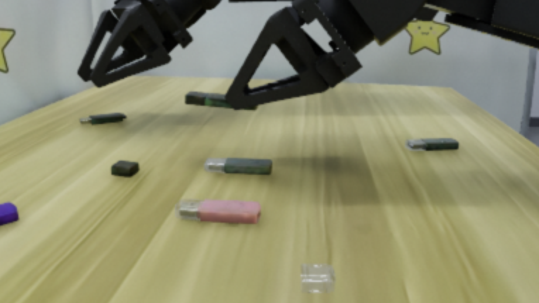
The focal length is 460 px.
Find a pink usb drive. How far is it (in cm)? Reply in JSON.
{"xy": [253, 210], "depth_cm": 27.5}
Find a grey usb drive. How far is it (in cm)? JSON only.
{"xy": [247, 169], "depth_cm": 35.3}
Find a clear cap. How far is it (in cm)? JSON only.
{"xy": [319, 272], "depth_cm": 20.8}
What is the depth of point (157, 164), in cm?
37.8
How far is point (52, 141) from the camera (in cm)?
43.6
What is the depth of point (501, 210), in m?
0.275
